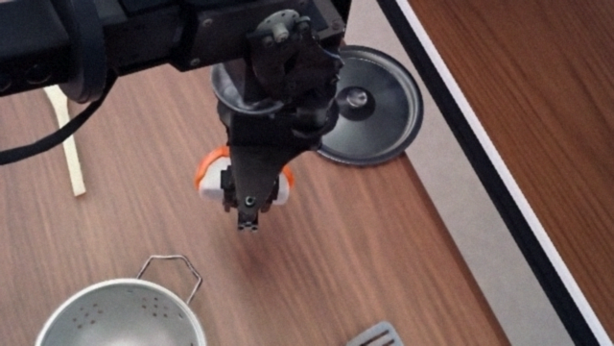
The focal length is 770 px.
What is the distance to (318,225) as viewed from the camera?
51.5cm

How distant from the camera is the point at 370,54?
22.52 inches

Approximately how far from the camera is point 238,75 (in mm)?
338

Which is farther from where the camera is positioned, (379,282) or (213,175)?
(379,282)

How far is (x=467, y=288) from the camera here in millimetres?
505

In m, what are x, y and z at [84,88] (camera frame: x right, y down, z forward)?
(-0.072, -0.027, 0.252)

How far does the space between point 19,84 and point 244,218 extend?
0.525ft

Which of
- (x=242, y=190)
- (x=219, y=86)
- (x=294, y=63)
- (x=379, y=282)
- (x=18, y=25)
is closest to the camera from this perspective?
(x=18, y=25)

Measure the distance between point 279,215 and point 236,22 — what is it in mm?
251

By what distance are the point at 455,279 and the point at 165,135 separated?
21.9cm

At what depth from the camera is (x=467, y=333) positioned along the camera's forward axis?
492mm

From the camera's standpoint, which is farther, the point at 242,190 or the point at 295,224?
the point at 295,224

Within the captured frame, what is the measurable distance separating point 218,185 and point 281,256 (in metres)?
0.088

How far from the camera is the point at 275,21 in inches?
11.42

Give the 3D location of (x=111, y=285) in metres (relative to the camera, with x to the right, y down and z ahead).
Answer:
(-0.113, 0.065, 0.449)

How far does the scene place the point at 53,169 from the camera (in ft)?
1.698

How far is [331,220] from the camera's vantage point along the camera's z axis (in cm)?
51.8
